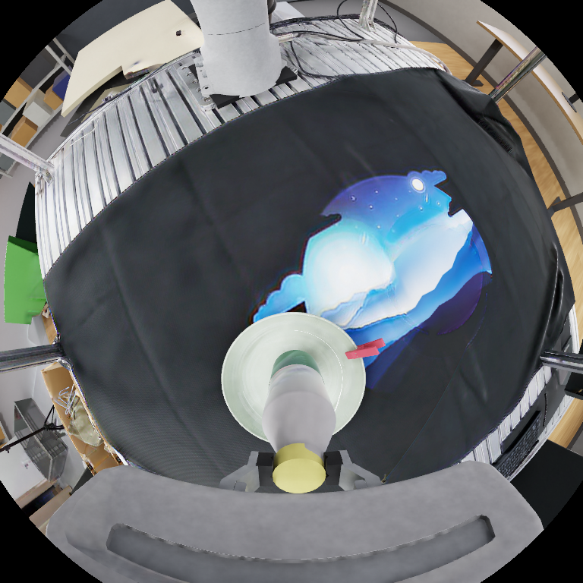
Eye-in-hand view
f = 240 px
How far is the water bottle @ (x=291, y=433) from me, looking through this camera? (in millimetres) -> That's 139 millimetres.
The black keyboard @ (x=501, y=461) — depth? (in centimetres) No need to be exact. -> 30 centimetres from the camera.
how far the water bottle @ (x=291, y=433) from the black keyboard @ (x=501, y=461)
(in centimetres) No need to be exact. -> Just about 61 centimetres.
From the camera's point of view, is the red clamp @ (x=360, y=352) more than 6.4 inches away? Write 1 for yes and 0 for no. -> 1
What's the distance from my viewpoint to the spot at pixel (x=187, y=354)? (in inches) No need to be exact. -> I'd estimate 13 inches.
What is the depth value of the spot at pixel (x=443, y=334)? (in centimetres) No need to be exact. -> The spot at pixel (x=443, y=334) sits about 34 centimetres away.
